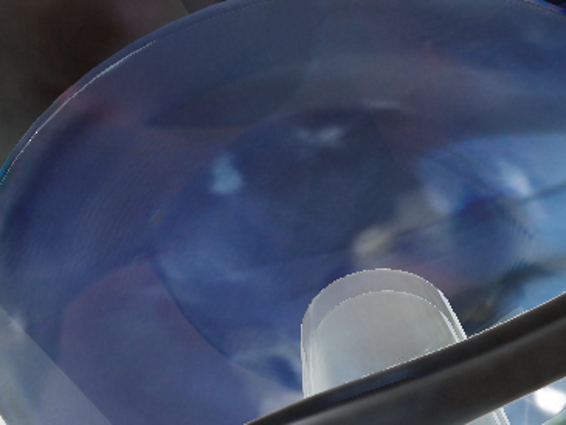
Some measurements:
Query: hey which is further back, pixel (149, 5) or pixel (521, 337)
Reply in plain English.
Result: Between pixel (149, 5) and pixel (521, 337), the object deeper in the scene is pixel (149, 5).
Query: How far back from the lens is pixel (535, 309)? Reply in plain English.
Result: In this image, the depth of pixel (535, 309) is roughly 8.9 inches.
Query: depth of pixel (90, 5)
Reply in plain English.
Result: From the viewpoint of this photo, pixel (90, 5) is 10.8 inches away.
Query: how far away is pixel (90, 5) from pixel (526, 315)
Reply in plain English.
Result: The Euclidean distance from pixel (526, 315) to pixel (90, 5) measures 5.9 inches.
Query: What distance separates pixel (389, 393) from the camera? Reply in plain English.
Result: The distance from the camera to pixel (389, 393) comes out to 9.1 inches.
Query: Range to pixel (526, 315)? Reply in plain English.
Result: Pixel (526, 315) is at a depth of 8.9 inches.
